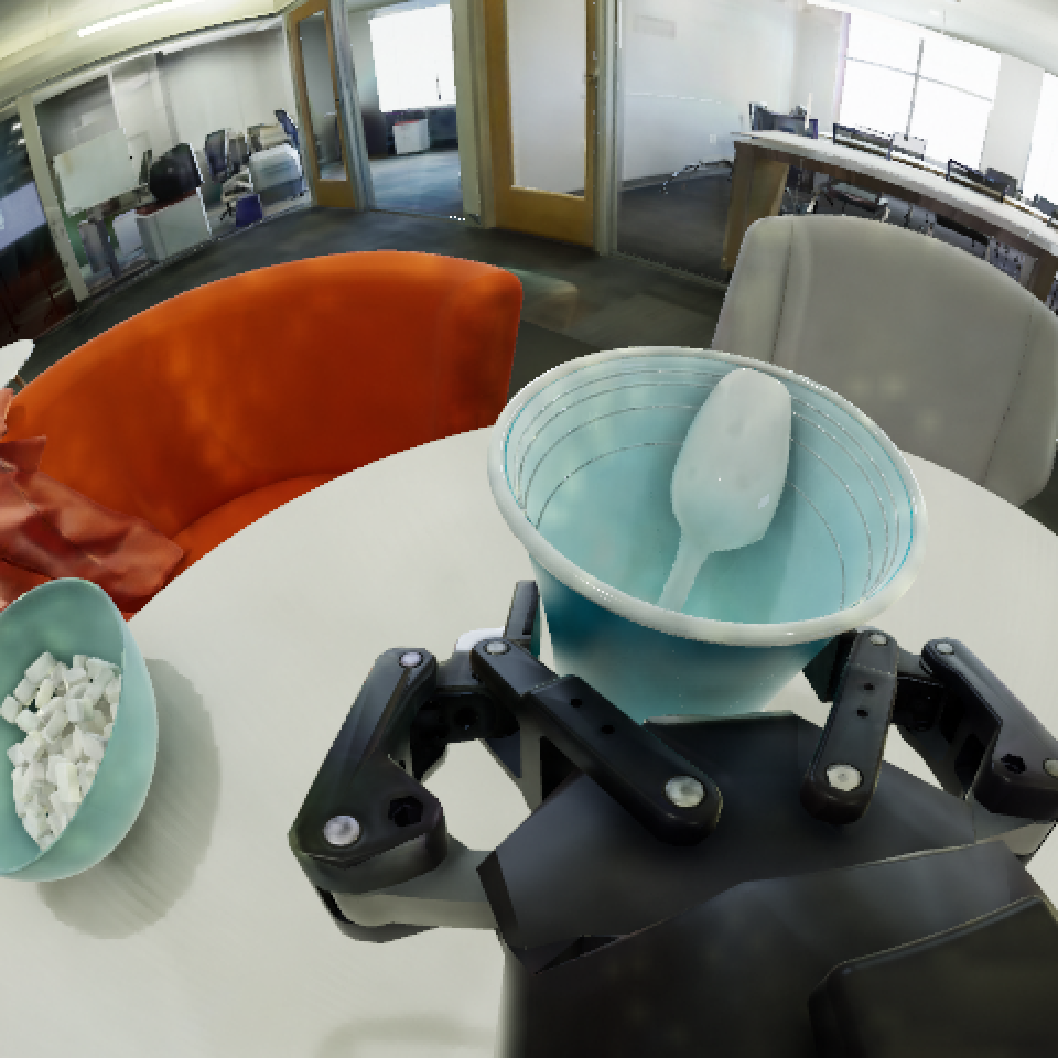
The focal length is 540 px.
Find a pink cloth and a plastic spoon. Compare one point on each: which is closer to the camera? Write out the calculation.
Pink cloth: at (56, 534), depth: about 49.8 cm
Plastic spoon: at (752, 426), depth: about 13.2 cm
Compare the depths: 13.2 < 49.8
Closer: plastic spoon
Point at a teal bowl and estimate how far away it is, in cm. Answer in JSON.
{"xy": [82, 613], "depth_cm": 23.1}
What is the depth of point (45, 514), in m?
0.48
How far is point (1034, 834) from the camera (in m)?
0.06
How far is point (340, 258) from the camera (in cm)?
68.3
